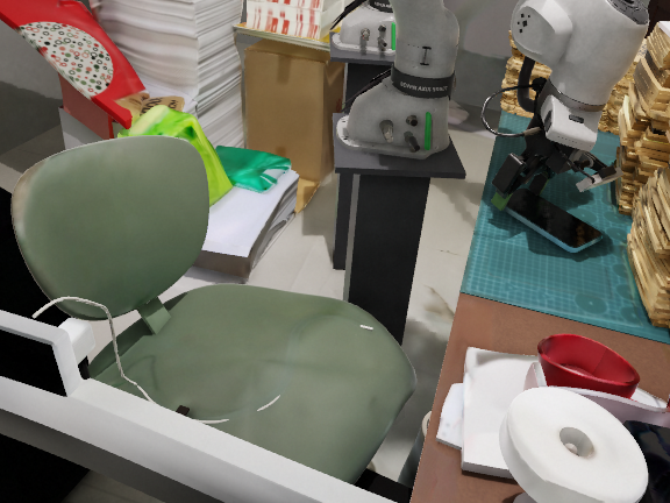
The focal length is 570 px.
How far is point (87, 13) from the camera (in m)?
2.045
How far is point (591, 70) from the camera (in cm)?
73.4
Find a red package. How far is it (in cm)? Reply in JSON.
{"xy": [76, 49], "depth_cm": 183.1}
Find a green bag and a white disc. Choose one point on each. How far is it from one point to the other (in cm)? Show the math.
Green bag: at (266, 174), depth ≈ 203.6 cm
White disc: at (541, 468), depth ≈ 41.2 cm
Difference in the image plane ≈ 60.6 cm
Depth difference = 203.6 - 41.2 = 162.4 cm
Straight-line distance = √(difference in the image plane² + depth difference²) = √(60.6² + 162.4²) = 173.3 cm
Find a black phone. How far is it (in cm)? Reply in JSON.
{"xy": [542, 214], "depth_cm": 91.4}
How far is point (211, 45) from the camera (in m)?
2.069
